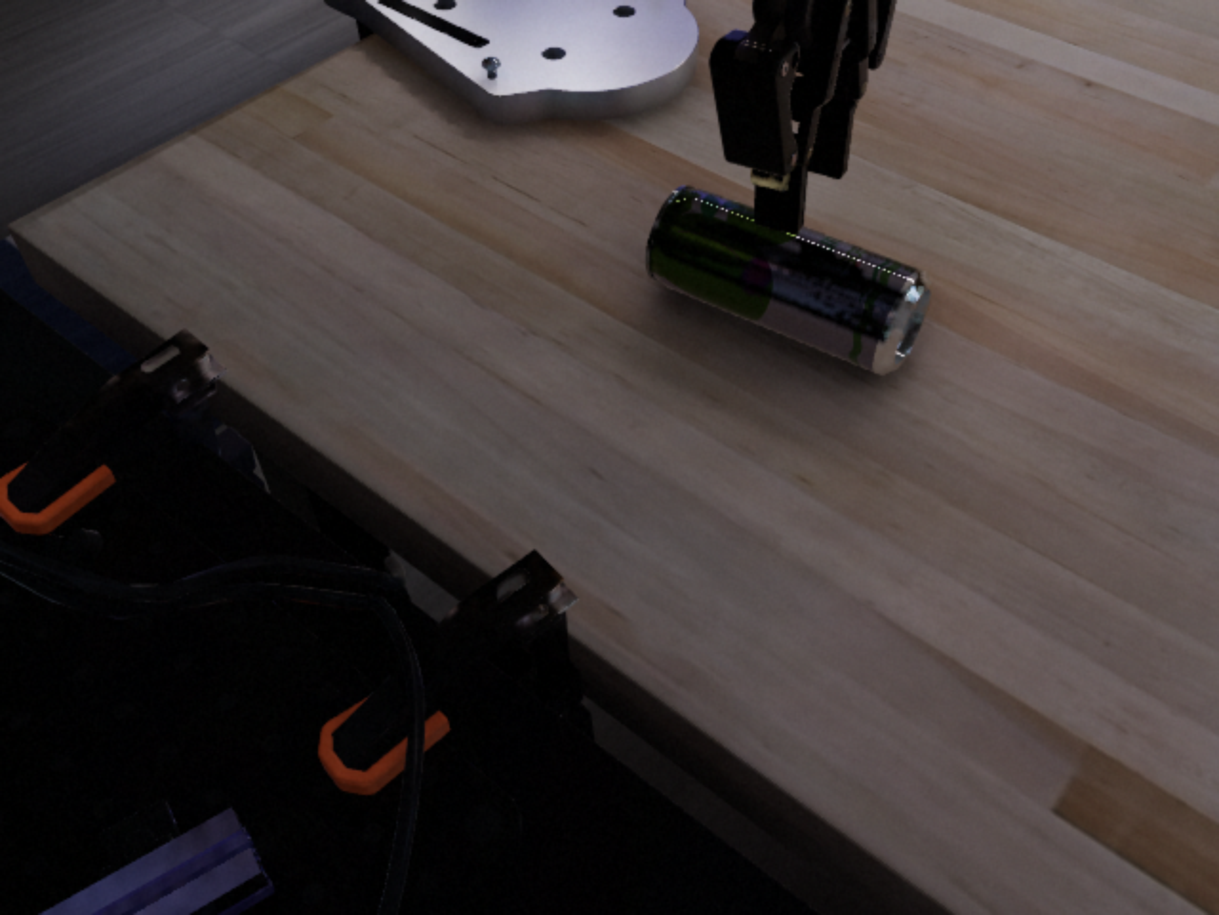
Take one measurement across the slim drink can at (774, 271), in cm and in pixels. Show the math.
Physical span ≈ 14.2 cm
Edges: (653, 223), (919, 329)
Span in pixels = √((919 - 653)² + (329 - 223)²) = 286 px
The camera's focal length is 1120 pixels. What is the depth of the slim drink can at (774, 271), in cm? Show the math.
Depth = focal length × physical span / span in pixels = 1120 × 14.2 / 286 = 55.6 cm
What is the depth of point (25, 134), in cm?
200.1
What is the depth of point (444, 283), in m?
0.602
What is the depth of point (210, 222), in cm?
63.9
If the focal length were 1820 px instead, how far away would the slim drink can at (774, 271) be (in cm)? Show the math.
Depth = focal length × physical span / span in pixels = 1820 × 14.2 / 286 = 90.4 cm
